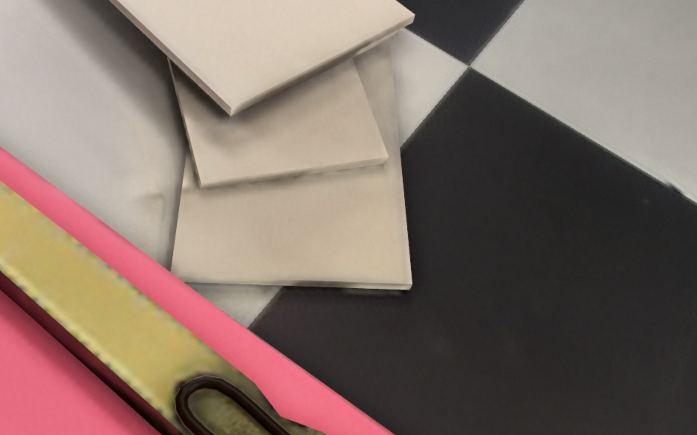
Which is nearer in depth, the yellow craft knife near column 70, row 296 or point column 435, row 185? yellow craft knife near column 70, row 296
Of point column 157, row 324 and point column 449, row 248, which is a longer way from the camera? point column 449, row 248
how far the yellow craft knife near column 70, row 296 from point column 435, row 185
Give it in m. 0.110
Determine whether point column 91, row 105 is positioned at a distance of less than 0.2 m from the camera. Yes or no? no
Compute the norm of the vector from point column 157, row 324 to point column 5, row 45. Give it in m. 0.111
